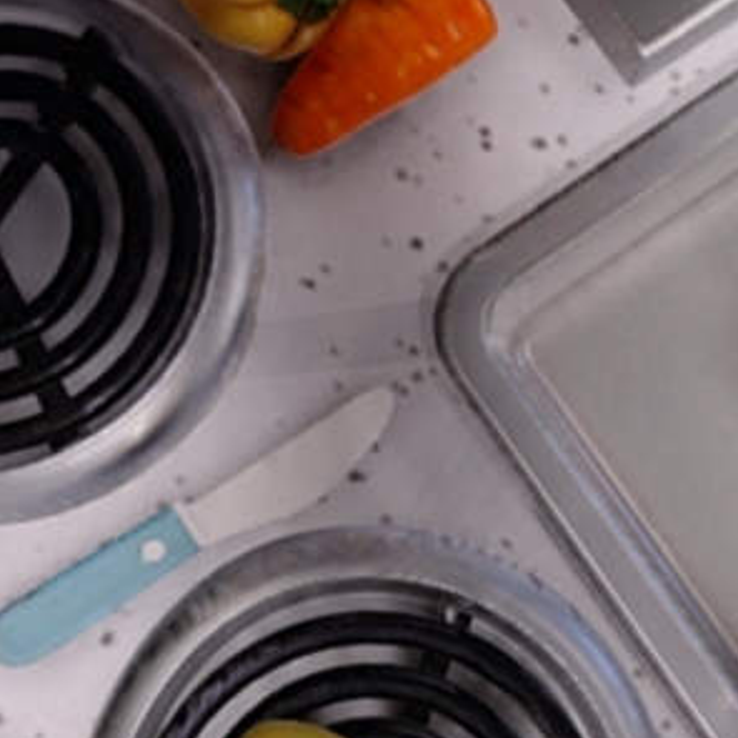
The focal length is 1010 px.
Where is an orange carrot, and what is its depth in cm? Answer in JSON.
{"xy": [311, 113], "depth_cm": 23.5}
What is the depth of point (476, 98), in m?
0.256
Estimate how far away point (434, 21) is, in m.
0.229
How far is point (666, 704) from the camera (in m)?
0.234
